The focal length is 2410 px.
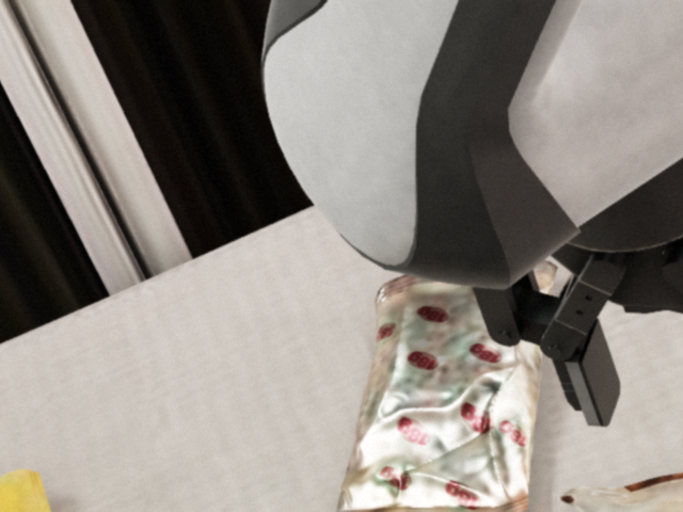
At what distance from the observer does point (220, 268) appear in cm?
123.5

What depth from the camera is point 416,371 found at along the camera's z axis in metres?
1.078

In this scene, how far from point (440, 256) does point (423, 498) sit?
465 millimetres

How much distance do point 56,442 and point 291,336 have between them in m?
0.126

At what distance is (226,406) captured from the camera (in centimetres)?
115.6

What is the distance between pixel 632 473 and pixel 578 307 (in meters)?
0.235

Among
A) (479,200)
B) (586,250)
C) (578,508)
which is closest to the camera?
(479,200)

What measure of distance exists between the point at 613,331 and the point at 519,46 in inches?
23.78

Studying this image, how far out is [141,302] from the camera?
1.234m

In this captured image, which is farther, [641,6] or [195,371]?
[195,371]

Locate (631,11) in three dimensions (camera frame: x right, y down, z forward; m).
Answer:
(0.070, -0.059, 0.581)

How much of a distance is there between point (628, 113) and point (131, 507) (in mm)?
583

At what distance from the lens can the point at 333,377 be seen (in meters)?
1.148

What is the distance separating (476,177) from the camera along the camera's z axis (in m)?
0.565

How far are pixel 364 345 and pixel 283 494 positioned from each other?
95mm

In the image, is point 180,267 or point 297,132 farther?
point 180,267

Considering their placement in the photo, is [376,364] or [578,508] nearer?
[578,508]

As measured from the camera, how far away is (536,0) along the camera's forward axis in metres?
0.502

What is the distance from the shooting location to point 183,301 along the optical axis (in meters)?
1.225

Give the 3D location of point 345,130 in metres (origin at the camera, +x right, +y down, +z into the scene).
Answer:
(0.001, -0.030, 0.581)

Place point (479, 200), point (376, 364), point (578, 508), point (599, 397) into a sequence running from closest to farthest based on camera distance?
point (479, 200)
point (599, 397)
point (578, 508)
point (376, 364)

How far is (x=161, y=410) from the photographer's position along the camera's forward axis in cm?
116.9

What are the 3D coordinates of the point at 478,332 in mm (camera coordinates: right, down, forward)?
(62, 34, 1085)
